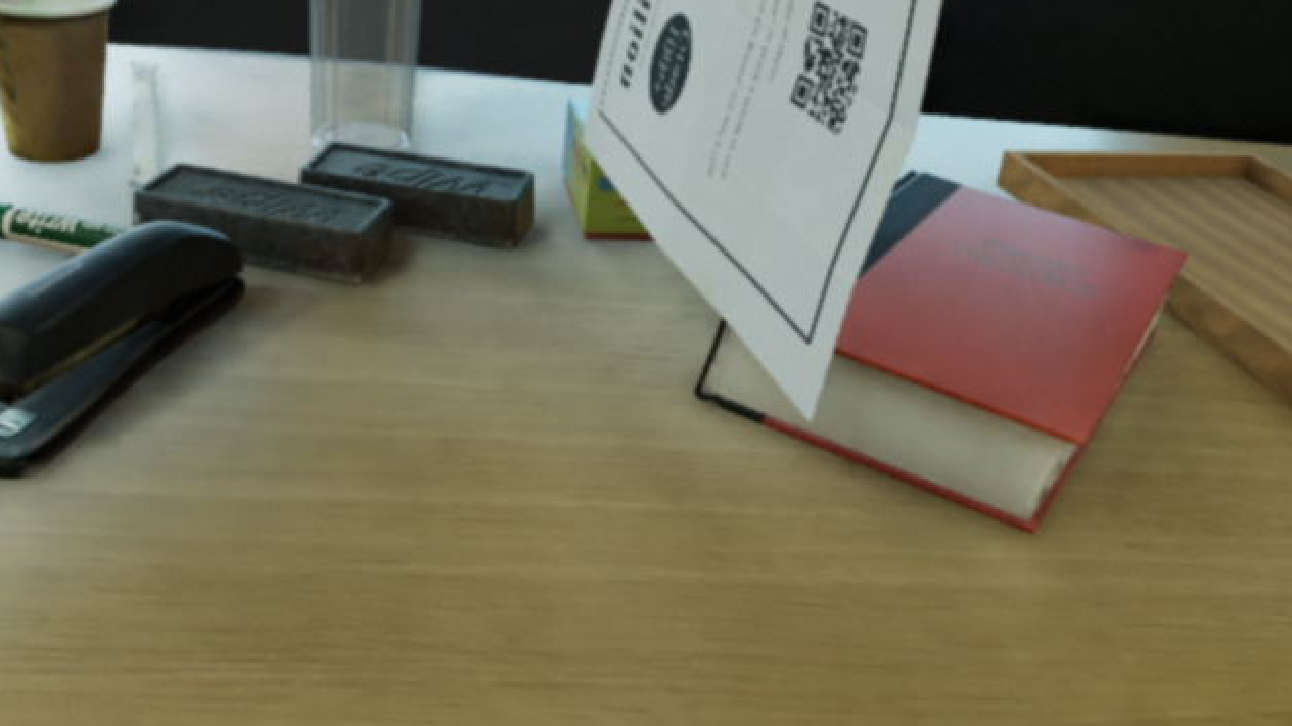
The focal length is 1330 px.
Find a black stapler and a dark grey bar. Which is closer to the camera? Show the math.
Black stapler: at (103, 318), depth: about 54.9 cm
Dark grey bar: at (469, 199), depth: about 73.2 cm
Depths: 54.9 < 73.2
Closer: black stapler
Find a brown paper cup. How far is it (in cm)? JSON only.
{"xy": [33, 39], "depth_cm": 75.0}
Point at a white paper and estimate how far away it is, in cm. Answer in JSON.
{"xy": [732, 13], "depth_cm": 54.0}
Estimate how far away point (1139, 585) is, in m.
0.520
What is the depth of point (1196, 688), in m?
0.469
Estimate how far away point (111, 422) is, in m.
0.554
